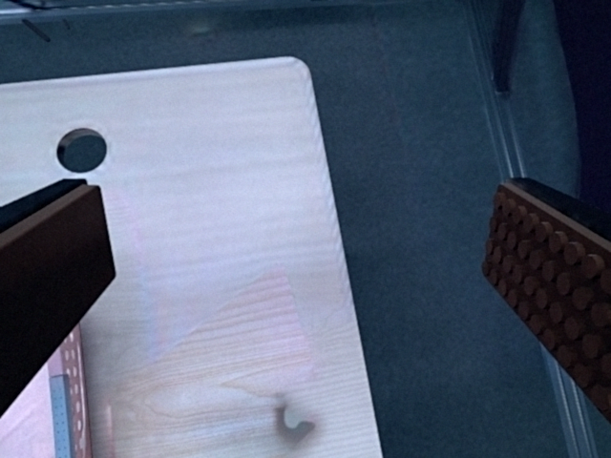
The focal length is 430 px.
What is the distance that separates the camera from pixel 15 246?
0.057 m

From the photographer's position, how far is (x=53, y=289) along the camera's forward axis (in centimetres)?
6.6

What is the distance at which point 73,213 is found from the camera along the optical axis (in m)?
0.072

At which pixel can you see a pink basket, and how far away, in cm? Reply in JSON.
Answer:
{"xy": [63, 384], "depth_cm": 32.0}

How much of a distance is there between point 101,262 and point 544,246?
0.078m

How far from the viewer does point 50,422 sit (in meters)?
0.379

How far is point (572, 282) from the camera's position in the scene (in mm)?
60

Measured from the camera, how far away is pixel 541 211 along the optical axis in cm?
6.9

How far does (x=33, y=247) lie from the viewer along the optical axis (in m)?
0.061

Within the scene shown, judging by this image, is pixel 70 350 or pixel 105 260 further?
pixel 70 350

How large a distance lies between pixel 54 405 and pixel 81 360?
3.28 inches

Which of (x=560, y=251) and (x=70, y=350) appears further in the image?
(x=70, y=350)

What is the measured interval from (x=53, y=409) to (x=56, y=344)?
31.0 centimetres

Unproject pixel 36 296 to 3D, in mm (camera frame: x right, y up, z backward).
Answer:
(-39, -10, -62)

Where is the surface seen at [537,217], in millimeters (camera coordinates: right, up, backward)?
(38, 2, -70)

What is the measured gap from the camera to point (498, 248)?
0.267 ft

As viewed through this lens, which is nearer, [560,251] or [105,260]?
[560,251]
